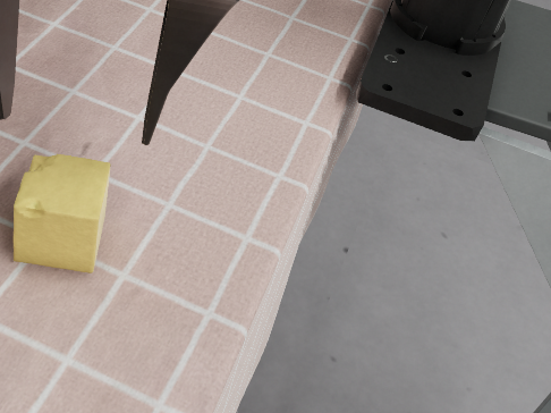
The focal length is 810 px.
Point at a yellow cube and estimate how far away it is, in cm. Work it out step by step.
Position in the image: (45, 221)
Edge pixels: (50, 266), (68, 155)
Size in pixels = √((68 - 50)² + (266 - 155)²) = 112 px
Physical size ≈ 4.7 cm
Depth = focal length · physical size / size in pixels = 810 · 4.7 / 112 = 34.0 cm
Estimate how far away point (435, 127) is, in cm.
43.8
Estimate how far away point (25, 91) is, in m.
0.42
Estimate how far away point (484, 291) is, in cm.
136.6
